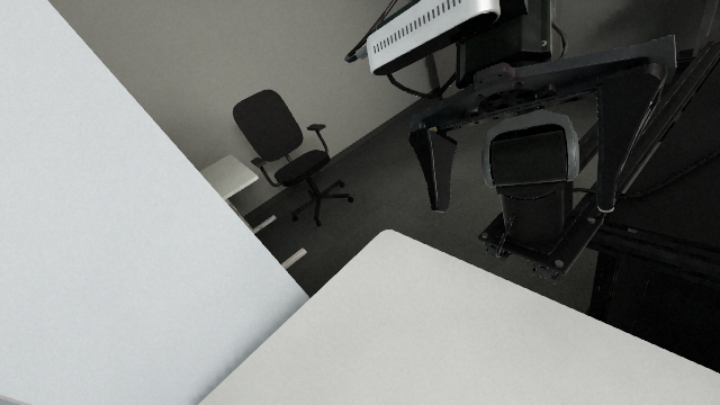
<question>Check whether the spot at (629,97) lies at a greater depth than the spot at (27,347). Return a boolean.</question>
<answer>false</answer>
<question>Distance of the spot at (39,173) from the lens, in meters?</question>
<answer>0.378 m</answer>
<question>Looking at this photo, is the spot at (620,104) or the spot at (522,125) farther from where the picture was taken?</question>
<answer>the spot at (522,125)</answer>
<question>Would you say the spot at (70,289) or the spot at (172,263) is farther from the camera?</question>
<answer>the spot at (172,263)</answer>
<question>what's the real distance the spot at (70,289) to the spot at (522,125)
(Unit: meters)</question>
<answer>0.712 m</answer>
